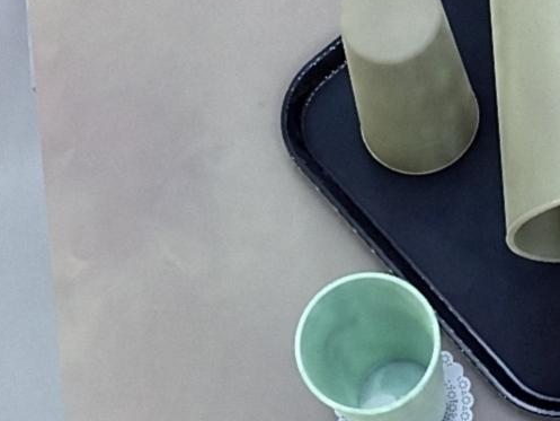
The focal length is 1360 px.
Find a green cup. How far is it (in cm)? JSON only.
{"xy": [367, 354], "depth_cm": 94.5}
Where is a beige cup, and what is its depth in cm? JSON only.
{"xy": [556, 106], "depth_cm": 61.4}
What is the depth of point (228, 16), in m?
1.067
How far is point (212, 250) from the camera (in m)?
1.023
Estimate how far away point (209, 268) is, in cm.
102.0
